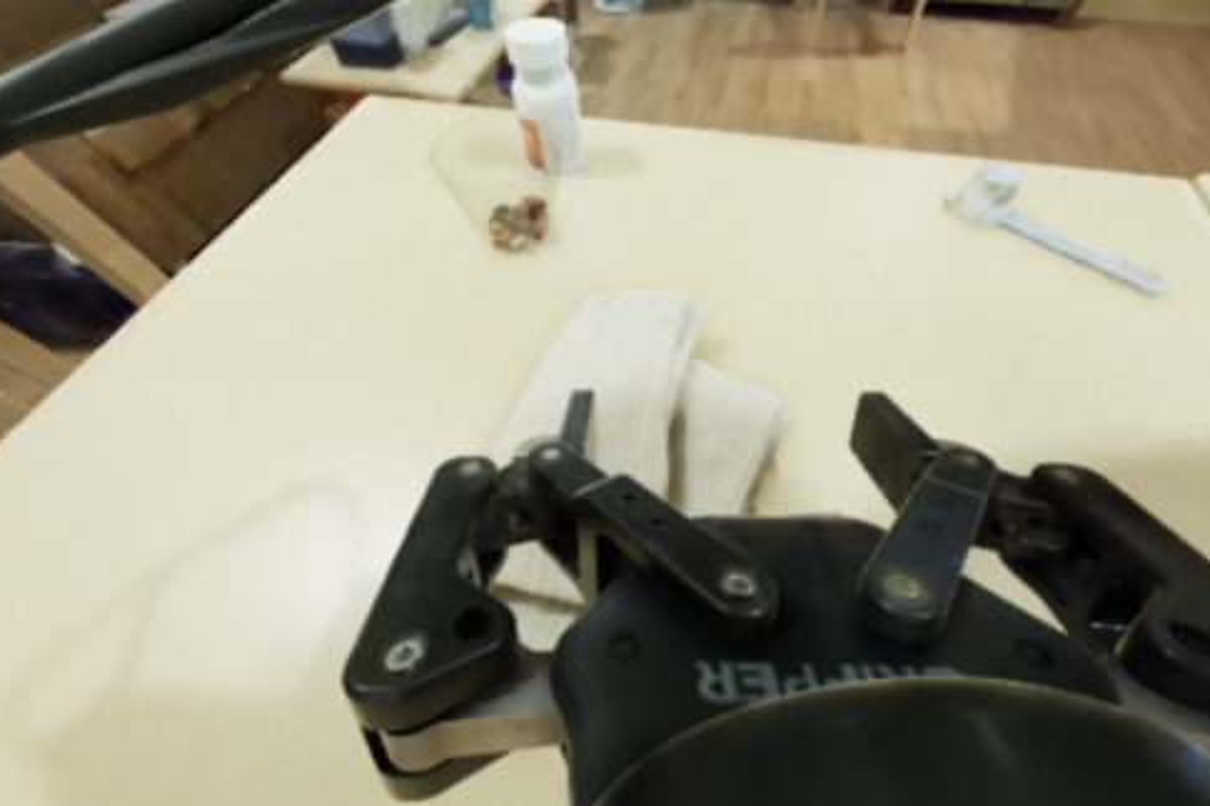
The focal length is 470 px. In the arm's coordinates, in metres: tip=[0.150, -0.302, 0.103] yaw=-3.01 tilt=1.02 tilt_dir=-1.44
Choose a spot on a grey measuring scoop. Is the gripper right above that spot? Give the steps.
Grey measuring scoop: pixel (999, 190)
Spot straight below the gripper: (696, 486)
Gap right in the image ≈ 0.229 m
Gap up in the image ≈ 0.223 m
Image right, in the arm's axes = (cos(yaw), sin(yaw)) = (cos(-3.01), sin(-3.01)) = (-0.991, -0.131)
Image up, in the arm's axes = (-sin(yaw), cos(yaw)) = (0.131, -0.991)
Move = gap right × image right + gap up × image up = 0.229 × (-0.991, -0.131) + 0.223 × (0.131, -0.991) = (-0.198, -0.251) m
New position = tip + move = (0.150, -0.302) + (-0.198, -0.251) = (-0.048, -0.553) m
Distance to move = √((-0.198)² + (-0.251)²) = 0.320 m
Lined up (within 0.02 m)? 0.320 ≥ 0.02, so no
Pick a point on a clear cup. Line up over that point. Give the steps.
Clear cup: pixel (522, 188)
Spot straight below the gripper: (696, 486)
Gap right in the image ≈ -0.103 m
Gap up in the image ≈ 0.177 m
Image right, in the arm's axes = (cos(yaw), sin(yaw)) = (cos(-3.01), sin(-3.01)) = (-0.991, -0.131)
Image up, in the arm's axes = (-sin(yaw), cos(yaw)) = (0.131, -0.991)
Move = gap right × image right + gap up × image up = -0.103 × (-0.991, -0.131) + 0.177 × (0.131, -0.991) = (0.125, -0.162) m
New position = tip + move = (0.150, -0.302) + (0.125, -0.162) = (0.275, -0.464) m
Distance to move = √(0.125² + (-0.162)²) = 0.205 m
Lined up to begin with (within 0.02 m)? 0.205 ≥ 0.02, so no
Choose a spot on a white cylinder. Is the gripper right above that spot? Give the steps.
White cylinder: pixel (542, 38)
Spot straight below the gripper: (696, 486)
Gap right in the image ≈ -0.097 m
Gap up in the image ≈ 0.293 m
Image right, in the arm's axes = (cos(yaw), sin(yaw)) = (cos(-3.01), sin(-3.01)) = (-0.991, -0.131)
Image up, in the arm's axes = (-sin(yaw), cos(yaw)) = (0.131, -0.991)
Move = gap right × image right + gap up × image up = -0.097 × (-0.991, -0.131) + 0.293 × (0.131, -0.991) = (0.135, -0.278) m
New position = tip + move = (0.150, -0.302) + (0.135, -0.278) = (0.285, -0.580) m
Distance to move = √(0.135² + (-0.278)²) = 0.309 m
Lined up (within 0.02 m)? 0.309 ≥ 0.02, so no
